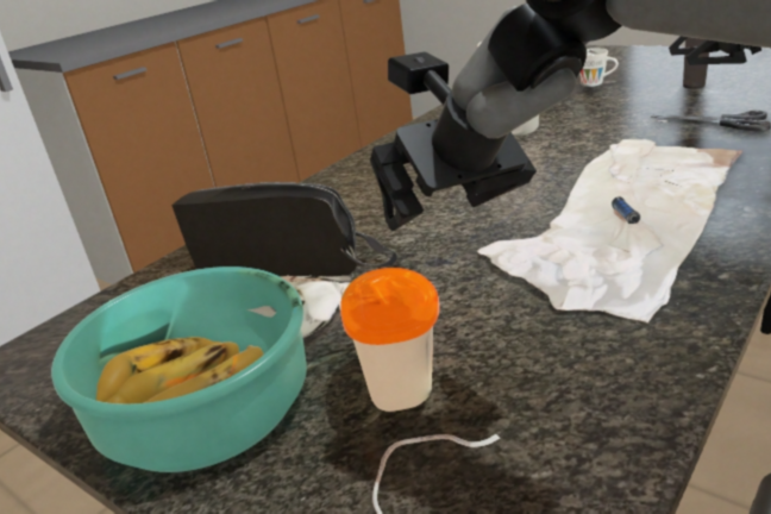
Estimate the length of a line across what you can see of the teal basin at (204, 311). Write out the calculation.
True size ≈ 22.1 cm
Edges: (73, 409), (302, 333)
Size in pixels = sqrt((302 - 73)^2 + (409 - 333)^2) = 241 px
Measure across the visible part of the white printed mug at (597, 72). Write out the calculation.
True size ≈ 9.2 cm
Edges: (593, 86), (605, 48)
Size in pixels = sqrt((605 - 593)^2 + (86 - 48)^2) = 40 px
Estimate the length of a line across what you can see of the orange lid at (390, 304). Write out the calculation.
True size ≈ 9.9 cm
Edges: (341, 313), (438, 297)
Size in pixels = sqrt((438 - 341)^2 + (313 - 297)^2) = 98 px
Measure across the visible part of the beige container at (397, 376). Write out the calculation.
True size ≈ 6.9 cm
Edges: (364, 376), (431, 365)
Size in pixels = sqrt((431 - 364)^2 + (376 - 365)^2) = 68 px
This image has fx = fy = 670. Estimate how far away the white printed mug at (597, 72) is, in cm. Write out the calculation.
Distance from the camera = focal length * true size / size in pixels = 670 * 9.2 / 40 = 154.1 cm
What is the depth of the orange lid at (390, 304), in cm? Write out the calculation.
Distance from the camera = focal length * true size / size in pixels = 670 * 9.9 / 98 = 67.7 cm
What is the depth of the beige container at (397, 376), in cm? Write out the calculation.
Distance from the camera = focal length * true size / size in pixels = 670 * 6.9 / 68 = 68.0 cm
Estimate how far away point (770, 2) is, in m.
0.360
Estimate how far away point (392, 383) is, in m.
0.672
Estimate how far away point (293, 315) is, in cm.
70.7
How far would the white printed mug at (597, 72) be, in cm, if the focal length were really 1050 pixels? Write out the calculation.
Distance from the camera = focal length * true size / size in pixels = 1050 * 9.2 / 40 = 241.5 cm
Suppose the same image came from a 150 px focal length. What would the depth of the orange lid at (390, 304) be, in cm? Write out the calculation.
Distance from the camera = focal length * true size / size in pixels = 150 * 9.9 / 98 = 15.2 cm
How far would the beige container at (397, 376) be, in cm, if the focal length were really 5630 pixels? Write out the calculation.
Distance from the camera = focal length * true size / size in pixels = 5630 * 6.9 / 68 = 571.3 cm
